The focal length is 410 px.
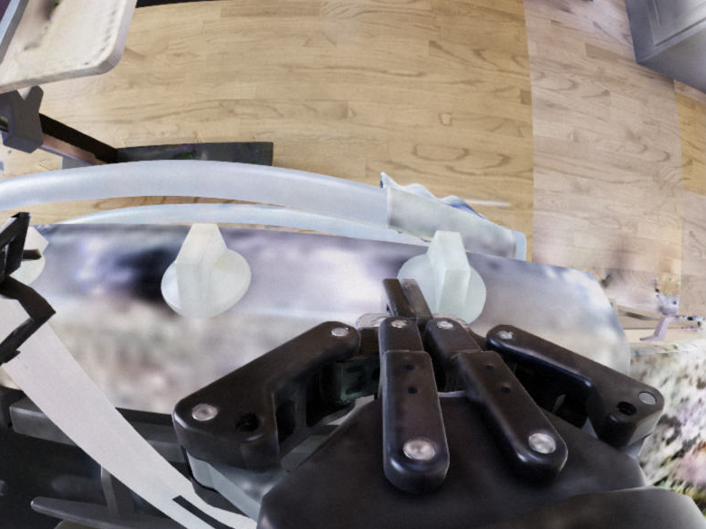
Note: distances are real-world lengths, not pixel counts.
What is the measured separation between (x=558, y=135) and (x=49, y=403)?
4.496ft

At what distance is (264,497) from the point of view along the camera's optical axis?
0.064m

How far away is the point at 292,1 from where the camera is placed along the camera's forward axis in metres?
1.092

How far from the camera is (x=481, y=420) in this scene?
83 millimetres

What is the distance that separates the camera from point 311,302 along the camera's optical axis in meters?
0.201

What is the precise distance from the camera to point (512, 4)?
112.9 cm

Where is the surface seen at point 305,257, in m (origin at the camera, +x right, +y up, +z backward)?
(-0.026, 0.004, -0.223)

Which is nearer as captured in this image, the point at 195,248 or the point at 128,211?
the point at 195,248

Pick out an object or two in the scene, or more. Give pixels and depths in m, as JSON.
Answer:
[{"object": "stove knob", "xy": [196, 270], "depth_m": 0.179}, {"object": "oven door handle", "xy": [254, 186], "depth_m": 0.269}]

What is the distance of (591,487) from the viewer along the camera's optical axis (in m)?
0.063

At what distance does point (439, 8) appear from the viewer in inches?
43.98

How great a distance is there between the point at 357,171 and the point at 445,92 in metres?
0.365

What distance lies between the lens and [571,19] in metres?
1.142

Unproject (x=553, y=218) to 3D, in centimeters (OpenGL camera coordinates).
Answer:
(61.9, 14.9, -116.0)

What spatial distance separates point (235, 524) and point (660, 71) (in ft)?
5.978

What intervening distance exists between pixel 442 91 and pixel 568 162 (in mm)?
456

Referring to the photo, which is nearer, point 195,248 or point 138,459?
point 138,459

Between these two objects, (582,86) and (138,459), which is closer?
(138,459)
